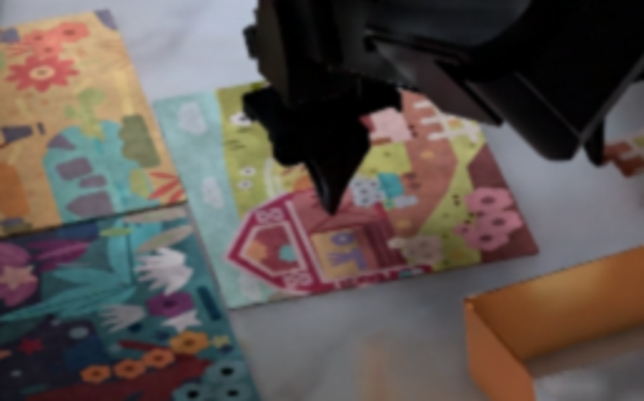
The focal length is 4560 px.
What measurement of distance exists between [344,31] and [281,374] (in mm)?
250

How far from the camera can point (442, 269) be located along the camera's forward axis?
3304mm

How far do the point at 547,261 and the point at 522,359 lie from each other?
0.13m

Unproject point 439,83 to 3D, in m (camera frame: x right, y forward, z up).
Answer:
(0.078, 3.035, 0.078)

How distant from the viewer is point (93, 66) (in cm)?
359.2

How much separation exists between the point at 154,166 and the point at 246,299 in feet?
0.68

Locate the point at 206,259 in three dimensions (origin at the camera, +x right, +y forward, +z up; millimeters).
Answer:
(-85, 3345, -43)

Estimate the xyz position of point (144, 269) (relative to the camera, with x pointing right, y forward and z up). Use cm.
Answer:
(-13.0, 333.5, -5.0)

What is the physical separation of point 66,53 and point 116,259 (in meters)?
0.31

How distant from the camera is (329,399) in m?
3.18

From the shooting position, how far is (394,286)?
10.808 feet

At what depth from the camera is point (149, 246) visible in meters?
3.36

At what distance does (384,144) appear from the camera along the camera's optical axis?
345.7cm

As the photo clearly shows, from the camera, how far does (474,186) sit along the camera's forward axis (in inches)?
133.68

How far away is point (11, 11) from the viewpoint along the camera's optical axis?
12.086ft

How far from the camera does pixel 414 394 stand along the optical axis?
317.6cm
